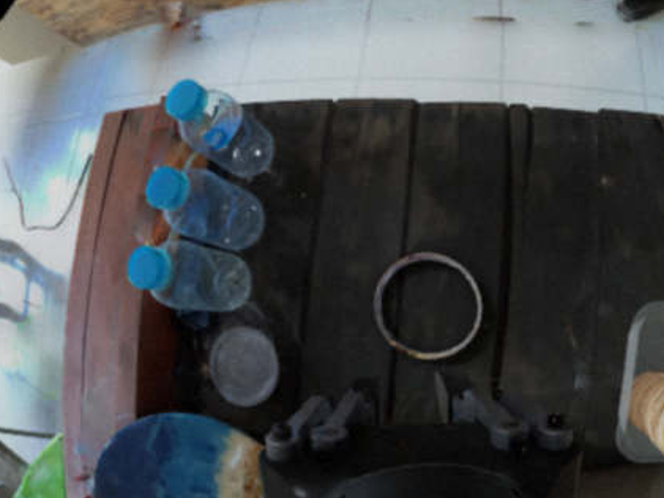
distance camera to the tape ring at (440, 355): 321 millimetres.
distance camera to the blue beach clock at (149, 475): 342 millimetres.
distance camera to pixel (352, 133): 391 millimetres.
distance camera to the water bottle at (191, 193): 315 millimetres.
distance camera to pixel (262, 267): 403 millimetres.
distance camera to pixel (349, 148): 390 millimetres.
